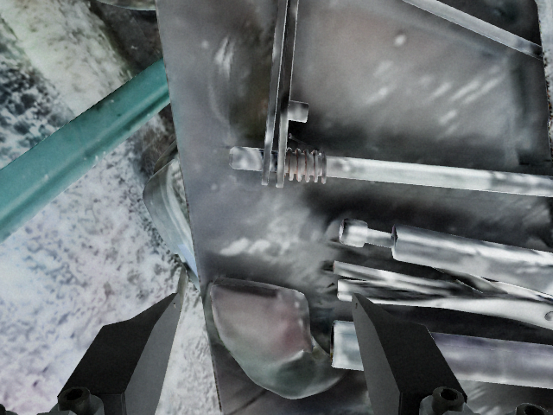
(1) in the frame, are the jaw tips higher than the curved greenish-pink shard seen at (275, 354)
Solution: Yes.
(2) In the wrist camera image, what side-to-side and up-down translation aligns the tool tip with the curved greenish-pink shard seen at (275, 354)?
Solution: Move 0.2cm to the right and 8.7cm down.
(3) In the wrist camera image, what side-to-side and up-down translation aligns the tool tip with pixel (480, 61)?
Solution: Move 10.0cm to the right and 7.5cm up.
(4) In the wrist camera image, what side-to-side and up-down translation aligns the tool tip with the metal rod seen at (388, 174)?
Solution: Move 5.9cm to the right and 2.2cm up.
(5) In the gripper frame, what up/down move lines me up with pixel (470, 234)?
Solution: It's 1.8cm down in the gripper's frame.
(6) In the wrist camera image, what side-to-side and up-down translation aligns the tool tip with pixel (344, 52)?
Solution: Move 3.5cm to the right and 8.0cm up.
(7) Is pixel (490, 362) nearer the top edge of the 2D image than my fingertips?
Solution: No.
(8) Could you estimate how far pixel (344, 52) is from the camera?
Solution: It's 22.9cm away.
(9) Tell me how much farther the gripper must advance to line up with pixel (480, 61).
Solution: About 9.8cm, forward only.
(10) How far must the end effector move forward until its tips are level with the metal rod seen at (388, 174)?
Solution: About 9.6cm along the axis.
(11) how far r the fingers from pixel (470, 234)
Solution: I estimate 16.5cm.
